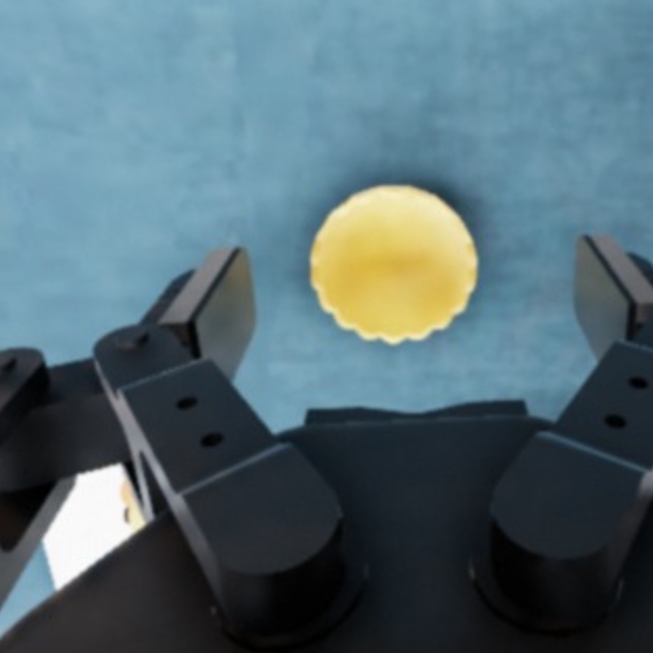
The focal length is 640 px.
Tell me whether pixel x=195, y=391 is closer to the camera than the yellow toy eggshell at x=364, y=247. Return a boolean.
true

What's the distance from my viewpoint to pixel x=336, y=508?
about 6.6 centimetres

Please identify which of pixel x=583, y=268 and pixel x=462, y=157 is nearest the camera.
pixel x=583, y=268

Find the real distance, not the image one, between the yellow toy eggshell at x=364, y=247 and pixel x=336, y=508.
about 13.4 centimetres

